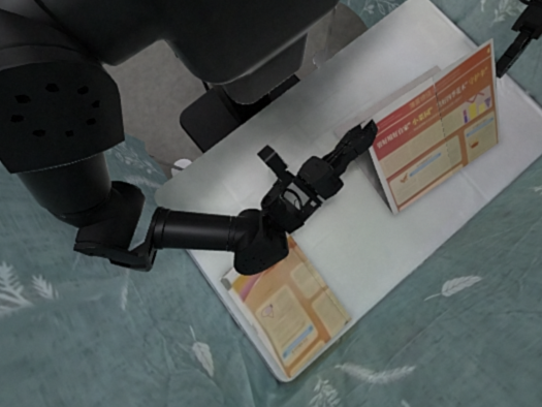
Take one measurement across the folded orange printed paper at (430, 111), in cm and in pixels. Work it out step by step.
True size ~ 27.0 cm
Edge pixels: (410, 81), (466, 165)
Size in the image = sqrt((466 - 410)**2 + (165 - 81)**2) = 101 px
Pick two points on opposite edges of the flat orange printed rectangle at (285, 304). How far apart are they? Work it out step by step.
True size ~ 18.0 cm
Edge pixels: (254, 328), (317, 281)
Size in the image = sqrt((317 - 254)**2 + (328 - 281)**2) = 79 px
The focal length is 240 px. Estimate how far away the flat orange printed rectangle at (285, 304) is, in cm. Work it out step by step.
Depth = focal length * true size / size in the image = 240 * 18.0 / 79 = 54.7 cm
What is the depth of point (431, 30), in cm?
69.5
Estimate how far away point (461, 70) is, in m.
0.52
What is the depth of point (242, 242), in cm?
46.1
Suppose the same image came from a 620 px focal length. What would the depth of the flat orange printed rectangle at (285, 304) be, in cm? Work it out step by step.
Depth = focal length * true size / size in the image = 620 * 18.0 / 79 = 141.3 cm
